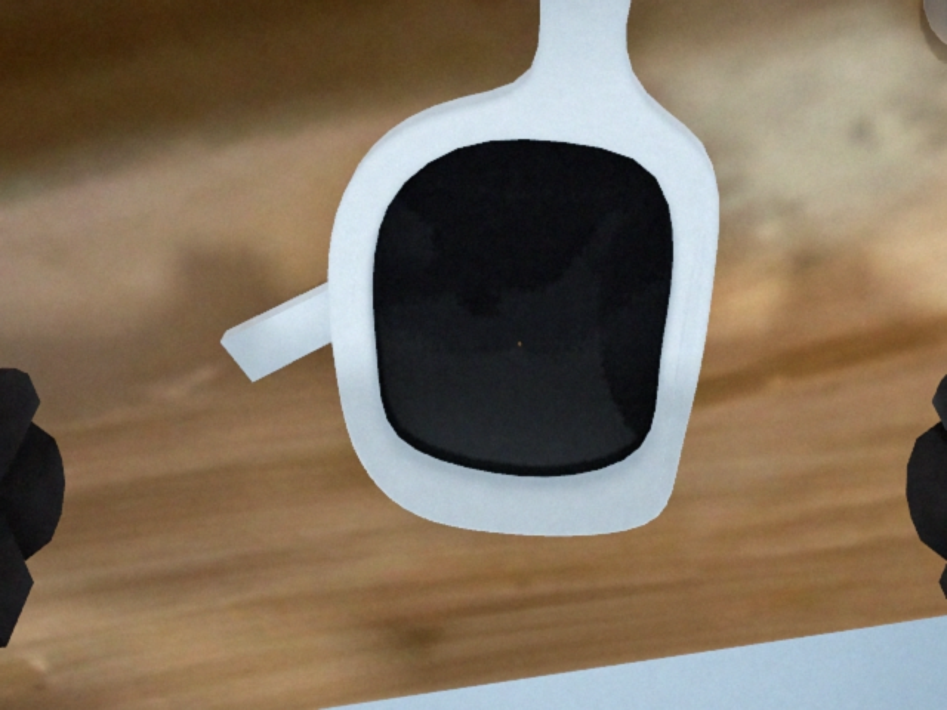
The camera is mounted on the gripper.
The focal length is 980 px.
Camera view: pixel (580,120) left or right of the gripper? right
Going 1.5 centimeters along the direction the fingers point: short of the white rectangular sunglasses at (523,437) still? Yes
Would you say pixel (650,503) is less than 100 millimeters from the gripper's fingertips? Yes
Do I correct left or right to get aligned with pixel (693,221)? right
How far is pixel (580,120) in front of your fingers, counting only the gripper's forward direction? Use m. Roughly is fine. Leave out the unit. 0.03
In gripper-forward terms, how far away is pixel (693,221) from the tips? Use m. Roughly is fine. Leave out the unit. 0.03
